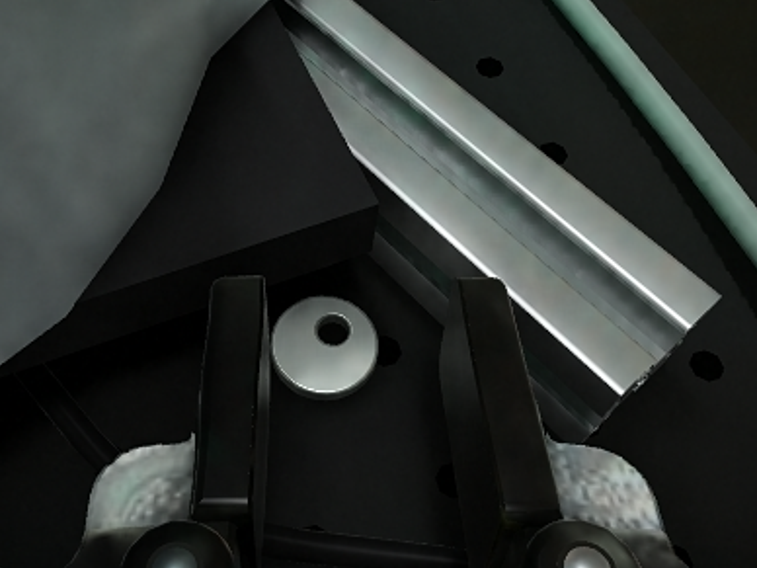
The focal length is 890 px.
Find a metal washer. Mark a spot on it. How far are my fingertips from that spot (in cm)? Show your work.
Where the fingertips would meet: pixel (355, 315), depth ≈ 13.1 cm
Metal washer: pixel (338, 371), depth ≈ 15.3 cm
Ahead = object depth - fingertip depth = 15.3 - 13.1 = 2.2 cm
Right of the fingertips ≈ -0.1 cm
Down from the fingertips ≈ 1.1 cm
Total distance = sqrt(ahead^2 + right^2 + down^2) = sqrt(2.2^2 + (-0.1)^2 + 1.1^2) = 2.5 cm
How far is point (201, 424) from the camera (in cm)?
10.6
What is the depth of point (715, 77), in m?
0.209
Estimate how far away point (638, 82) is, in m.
0.181
